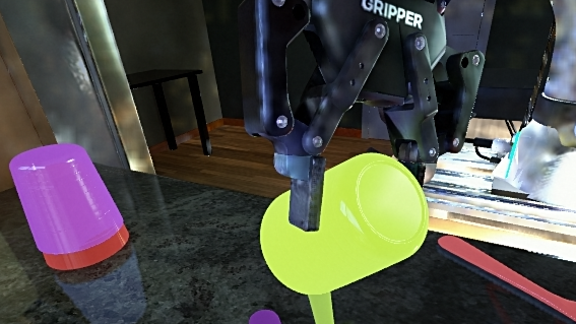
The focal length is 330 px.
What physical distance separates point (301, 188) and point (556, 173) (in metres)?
0.48

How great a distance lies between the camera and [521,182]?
50.3cm

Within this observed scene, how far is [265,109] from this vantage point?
142 millimetres

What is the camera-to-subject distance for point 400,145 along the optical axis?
0.20 m

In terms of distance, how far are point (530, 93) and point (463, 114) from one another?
922mm

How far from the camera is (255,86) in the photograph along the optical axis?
148 mm

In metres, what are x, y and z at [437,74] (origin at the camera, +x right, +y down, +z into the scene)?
(0.090, -0.050, 0.204)

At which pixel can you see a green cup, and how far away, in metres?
(356, 229), 0.147 metres

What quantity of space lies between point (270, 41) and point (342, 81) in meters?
0.04

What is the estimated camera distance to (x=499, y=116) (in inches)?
38.03

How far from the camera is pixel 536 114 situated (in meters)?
0.49

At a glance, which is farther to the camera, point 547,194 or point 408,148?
point 547,194

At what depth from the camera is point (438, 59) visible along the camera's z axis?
0.617 ft

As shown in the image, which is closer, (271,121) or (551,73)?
(271,121)

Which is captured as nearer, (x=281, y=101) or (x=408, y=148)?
(x=281, y=101)

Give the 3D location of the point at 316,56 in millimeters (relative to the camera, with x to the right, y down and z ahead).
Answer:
(15, -50, 171)

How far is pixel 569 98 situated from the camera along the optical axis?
442 mm

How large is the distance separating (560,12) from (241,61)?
48.8 cm
